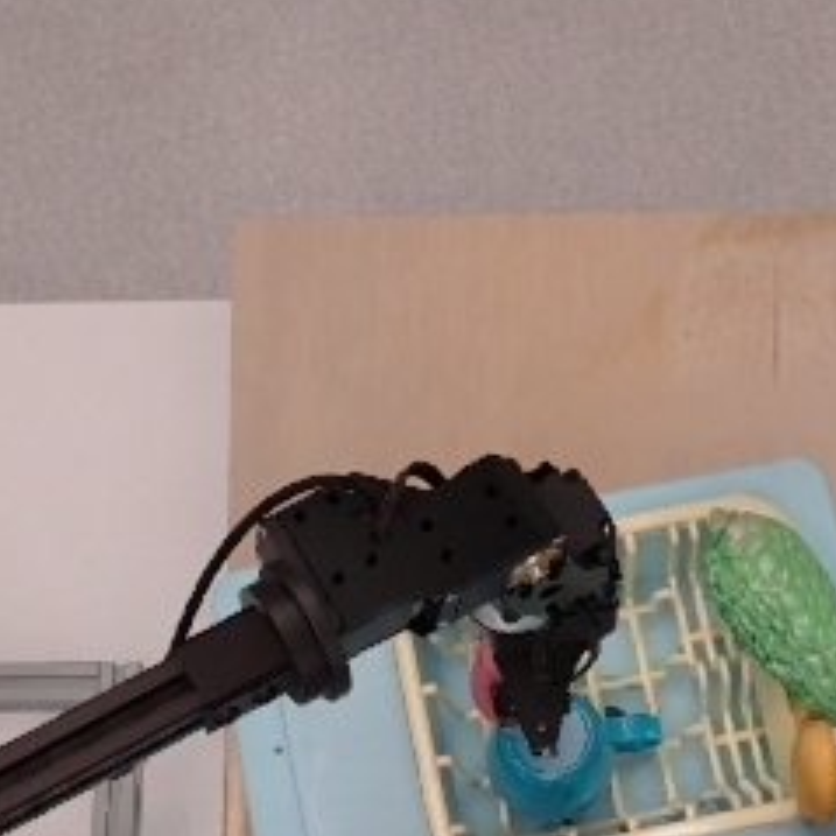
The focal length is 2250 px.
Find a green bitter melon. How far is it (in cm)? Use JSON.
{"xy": [816, 652], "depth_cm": 90.5}
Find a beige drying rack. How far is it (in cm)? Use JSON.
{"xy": [781, 739], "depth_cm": 95.4}
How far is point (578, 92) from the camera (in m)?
1.979
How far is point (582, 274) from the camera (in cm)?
111.9
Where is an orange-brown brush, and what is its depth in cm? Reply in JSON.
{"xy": [823, 750], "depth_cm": 89.9}
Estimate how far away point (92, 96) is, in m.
2.009
